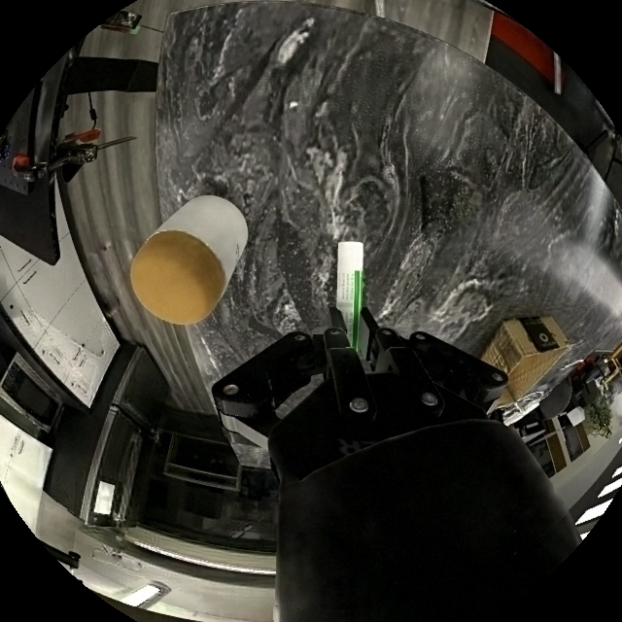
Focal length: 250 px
Operator: Is the gap between the camera and the green marker located at x=354, y=284 smaller than 8 centimeters? Return JSON.
Robot: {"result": false}
Operator: Is the gap between the camera and the point at x=289, y=50 smaller than 10 centimeters? Return JSON.
Robot: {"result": false}
Operator: Is the gap between the camera and the point at x=282, y=431 smaller than 3 centimeters? Return JSON.
Robot: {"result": false}
